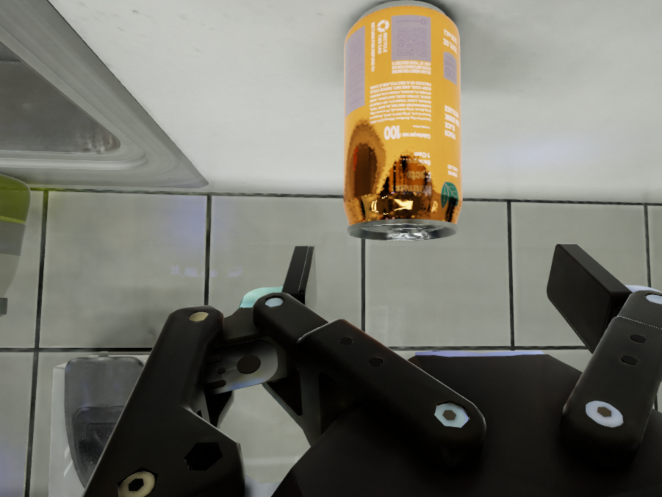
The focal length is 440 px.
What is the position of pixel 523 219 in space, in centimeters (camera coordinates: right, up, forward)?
(26.5, 4.0, 59.9)

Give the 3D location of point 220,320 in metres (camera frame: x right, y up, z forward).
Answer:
(-0.027, -0.018, 0.110)

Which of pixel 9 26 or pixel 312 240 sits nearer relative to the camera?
pixel 9 26

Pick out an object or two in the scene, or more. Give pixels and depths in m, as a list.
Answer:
- orange can (380, 192): 0.191 m

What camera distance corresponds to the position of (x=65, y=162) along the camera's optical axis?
472 mm

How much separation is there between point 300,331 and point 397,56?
0.144m

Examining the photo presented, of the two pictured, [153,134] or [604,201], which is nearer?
[153,134]

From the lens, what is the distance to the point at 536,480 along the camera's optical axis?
0.068 meters

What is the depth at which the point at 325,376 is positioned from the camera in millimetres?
95

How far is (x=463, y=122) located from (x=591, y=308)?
0.800 ft

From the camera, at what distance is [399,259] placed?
585 millimetres

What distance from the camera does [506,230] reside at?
1.957 ft

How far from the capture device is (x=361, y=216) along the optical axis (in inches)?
7.88

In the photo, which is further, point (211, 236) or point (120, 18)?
point (211, 236)

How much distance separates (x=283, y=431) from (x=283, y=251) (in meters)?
0.230

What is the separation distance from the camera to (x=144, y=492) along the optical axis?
0.217 ft

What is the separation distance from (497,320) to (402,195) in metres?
0.455

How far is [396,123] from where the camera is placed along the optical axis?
0.192 meters
